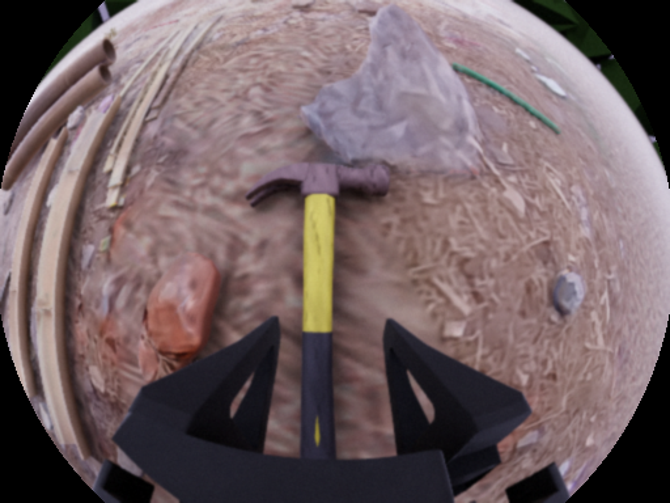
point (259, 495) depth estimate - 2.3 cm
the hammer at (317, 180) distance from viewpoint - 16.5 cm
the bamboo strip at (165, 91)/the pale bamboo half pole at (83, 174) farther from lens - The bamboo strip
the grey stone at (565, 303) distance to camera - 14.9 cm
